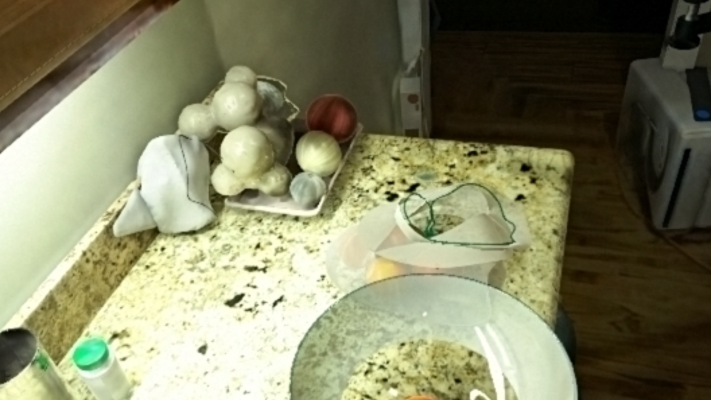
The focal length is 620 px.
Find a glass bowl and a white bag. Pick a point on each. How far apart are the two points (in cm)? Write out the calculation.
Glass bowl: pixel (441, 338), depth ≈ 76.9 cm
White bag: pixel (454, 248), depth ≈ 82.9 cm
Offset across the image ≈ 11.4 cm
Depth offset = 82.9 - 76.9 = 6.0 cm
Straight-line distance = √(offset across the image² + depth offset²) = √(11.4² + 6.0²) = 12.9 cm
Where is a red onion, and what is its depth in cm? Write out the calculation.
Location: (340, 121)
Edge pixels: (309, 106), (356, 126)
Size in pixels = √((356 - 309)² + (126 - 106)²) = 51 px
Real size ≈ 9.3 cm
Depth = focal length × real size / size in pixels = 620 × 9.3 / 51 = 113.1 cm
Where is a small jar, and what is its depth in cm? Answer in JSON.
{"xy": [108, 375], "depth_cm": 78.0}
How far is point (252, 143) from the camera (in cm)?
98.4
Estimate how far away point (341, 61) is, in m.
1.843
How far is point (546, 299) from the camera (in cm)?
83.3
